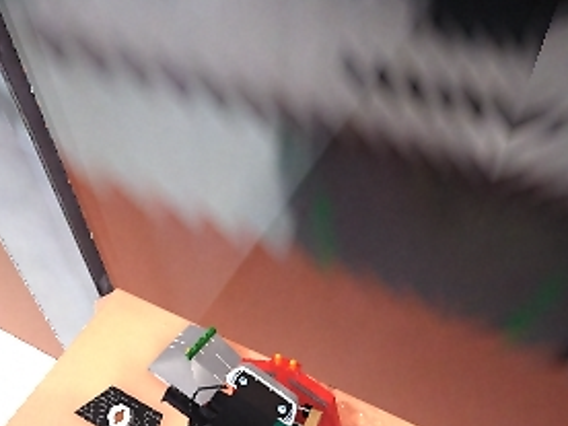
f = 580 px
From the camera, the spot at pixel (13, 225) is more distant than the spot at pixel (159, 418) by 21.1cm.
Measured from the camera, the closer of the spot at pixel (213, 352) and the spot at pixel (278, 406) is the spot at pixel (278, 406).
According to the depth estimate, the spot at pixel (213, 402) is 59.5cm from the camera.
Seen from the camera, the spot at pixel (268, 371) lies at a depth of 73.4cm.
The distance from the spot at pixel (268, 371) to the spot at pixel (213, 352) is 21.8cm.
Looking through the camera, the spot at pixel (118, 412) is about 88.8cm away.
